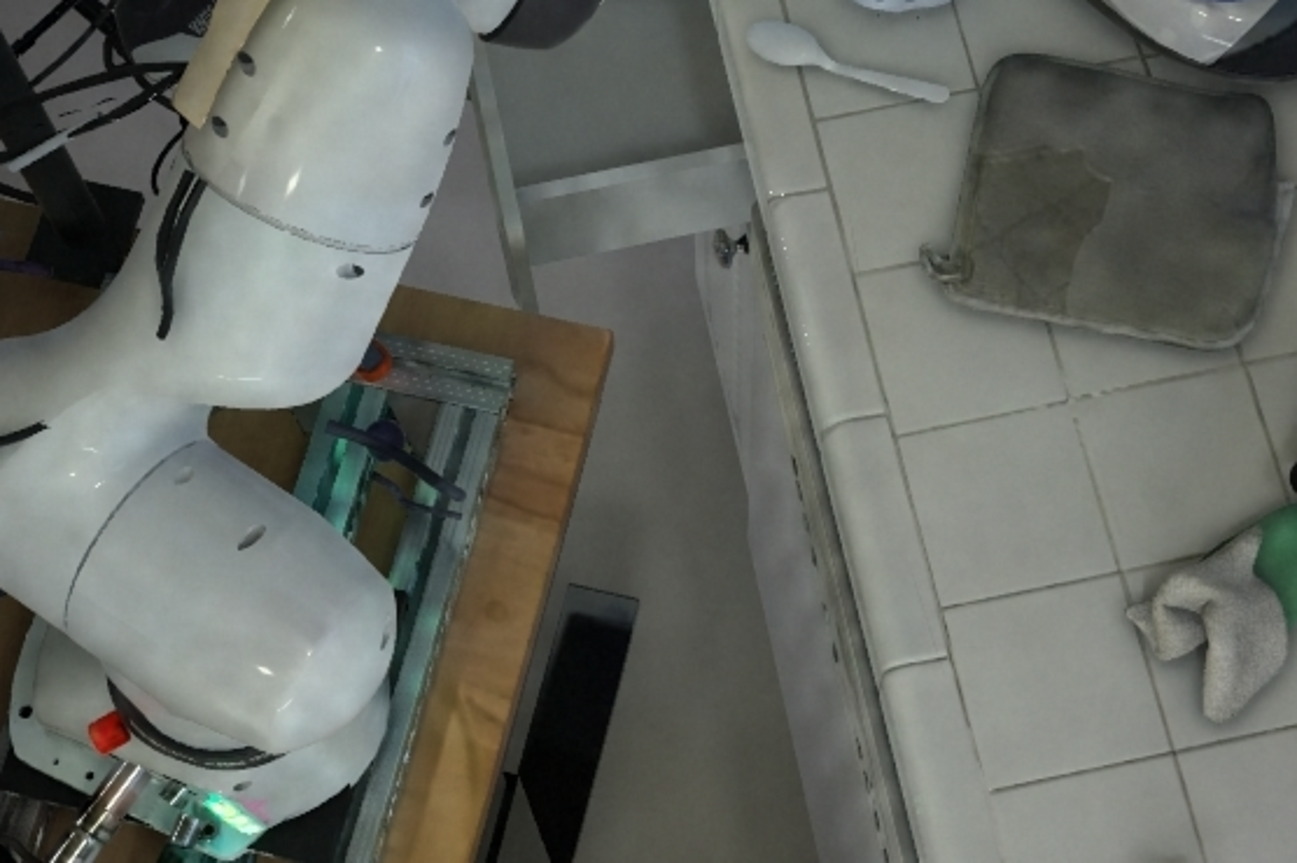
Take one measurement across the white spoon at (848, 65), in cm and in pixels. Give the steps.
Actual size: about 14.5 cm
Opposite edges: (744, 30), (946, 98)
Apparent size = sqrt((946 - 744)^2 + (98 - 30)^2) = 213 px
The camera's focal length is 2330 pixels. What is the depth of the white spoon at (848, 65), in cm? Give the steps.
Depth = focal length * actual size / apparent size = 2330 * 14.5 / 213 = 158.6 cm
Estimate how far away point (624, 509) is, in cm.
237.9
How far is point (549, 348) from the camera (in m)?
1.528
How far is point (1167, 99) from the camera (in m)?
1.513
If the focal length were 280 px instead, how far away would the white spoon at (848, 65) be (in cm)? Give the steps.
Depth = focal length * actual size / apparent size = 280 * 14.5 / 213 = 19.1 cm
